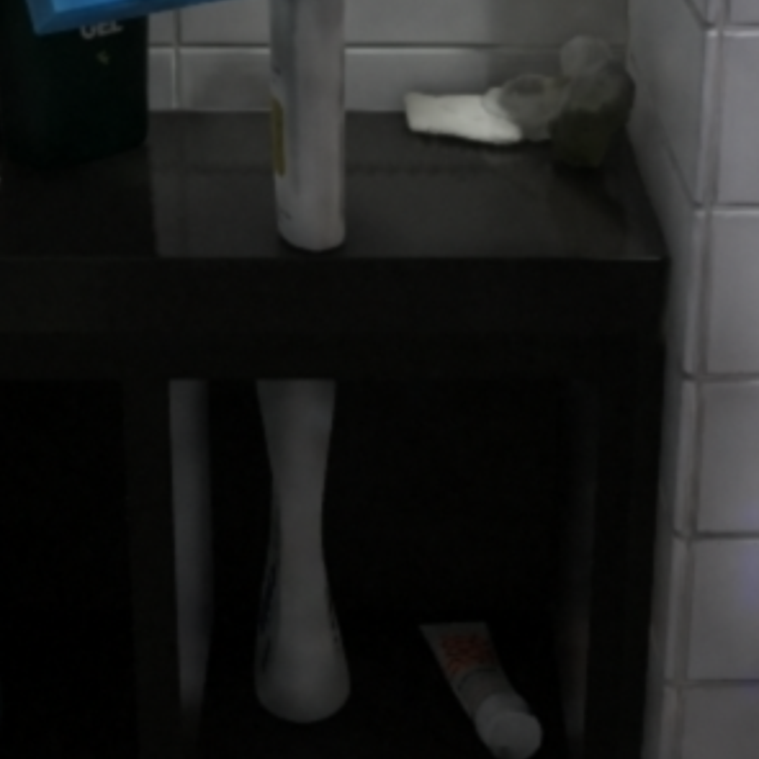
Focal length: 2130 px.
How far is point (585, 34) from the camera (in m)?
1.072
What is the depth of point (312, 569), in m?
1.028
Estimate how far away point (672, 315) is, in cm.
91.5
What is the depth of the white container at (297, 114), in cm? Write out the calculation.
True size ≈ 3.0 cm
Endpoints: (272, 114), (344, 114)
Apparent size = 344 - 272 = 72 px
Distance = focal length × true size / apparent size = 2130 × 3.0 / 72 = 88.8 cm
